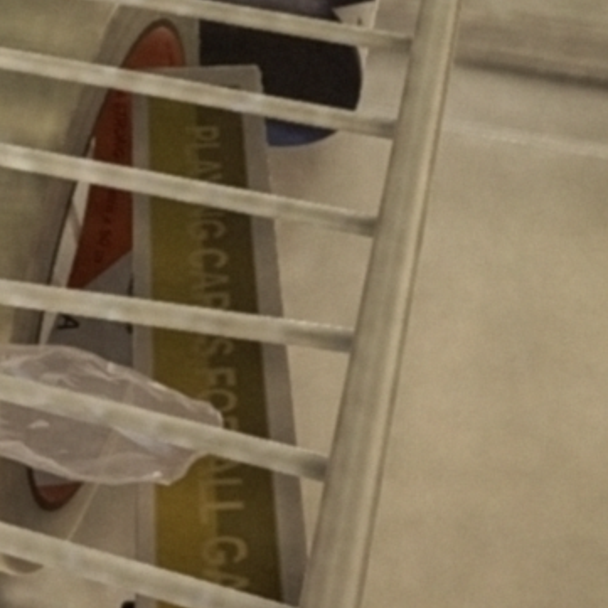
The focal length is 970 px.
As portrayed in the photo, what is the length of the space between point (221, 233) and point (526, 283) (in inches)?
5.34

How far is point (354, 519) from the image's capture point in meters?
0.080

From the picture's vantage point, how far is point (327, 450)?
0.217 meters

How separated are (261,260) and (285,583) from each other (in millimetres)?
38

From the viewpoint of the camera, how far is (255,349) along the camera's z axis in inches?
4.47

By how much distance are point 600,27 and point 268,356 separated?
20.6 centimetres

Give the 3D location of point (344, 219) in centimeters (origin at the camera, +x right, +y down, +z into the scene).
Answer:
(0.4, -0.9, 10.0)

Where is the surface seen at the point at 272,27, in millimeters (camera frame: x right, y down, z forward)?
(-4, -33, 114)

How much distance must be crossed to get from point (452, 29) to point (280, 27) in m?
0.020

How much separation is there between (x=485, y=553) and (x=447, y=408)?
0.104 ft

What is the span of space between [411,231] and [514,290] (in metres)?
0.150

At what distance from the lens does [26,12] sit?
0.393 ft

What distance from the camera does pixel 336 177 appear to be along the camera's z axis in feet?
0.833

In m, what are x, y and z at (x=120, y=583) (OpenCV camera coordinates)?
(-0.015, 0.023, 0.081)

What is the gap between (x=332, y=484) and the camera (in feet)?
0.270

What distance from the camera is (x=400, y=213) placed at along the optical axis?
0.095 metres

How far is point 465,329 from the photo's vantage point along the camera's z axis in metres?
0.233

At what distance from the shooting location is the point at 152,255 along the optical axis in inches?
4.65
